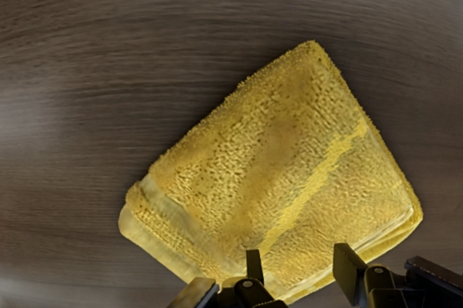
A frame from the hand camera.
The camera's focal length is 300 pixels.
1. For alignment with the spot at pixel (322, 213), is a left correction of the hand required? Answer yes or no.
no
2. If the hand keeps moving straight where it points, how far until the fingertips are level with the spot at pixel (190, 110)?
around 2.5 cm
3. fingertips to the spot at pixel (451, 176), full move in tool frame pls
14.5 cm right / 4.4 cm up / 4.5 cm forward
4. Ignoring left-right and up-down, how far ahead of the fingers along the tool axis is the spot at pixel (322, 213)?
around 3.2 cm
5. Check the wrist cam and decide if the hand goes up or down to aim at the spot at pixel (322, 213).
up
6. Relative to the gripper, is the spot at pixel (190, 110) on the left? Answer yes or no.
yes
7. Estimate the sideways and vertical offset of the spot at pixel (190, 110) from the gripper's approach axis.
6.2 cm left / 8.7 cm up
